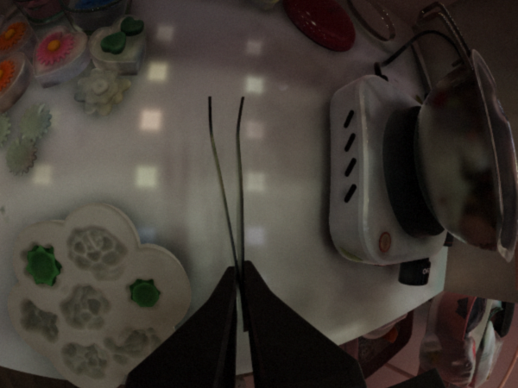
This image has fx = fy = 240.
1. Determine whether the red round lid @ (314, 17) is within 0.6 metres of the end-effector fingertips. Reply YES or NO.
YES
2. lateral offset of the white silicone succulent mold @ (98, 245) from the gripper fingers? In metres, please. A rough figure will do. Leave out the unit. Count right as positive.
-0.08
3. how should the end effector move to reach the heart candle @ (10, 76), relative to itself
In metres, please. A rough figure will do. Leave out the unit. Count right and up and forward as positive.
[-0.15, +0.11, +0.04]
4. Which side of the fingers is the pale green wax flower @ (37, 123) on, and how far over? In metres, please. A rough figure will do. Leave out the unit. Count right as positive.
-0.14
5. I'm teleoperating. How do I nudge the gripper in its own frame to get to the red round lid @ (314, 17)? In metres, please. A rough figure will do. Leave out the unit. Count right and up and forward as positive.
[+0.08, +0.16, +0.16]
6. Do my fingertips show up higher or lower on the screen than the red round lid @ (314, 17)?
lower
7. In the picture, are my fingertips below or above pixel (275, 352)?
above
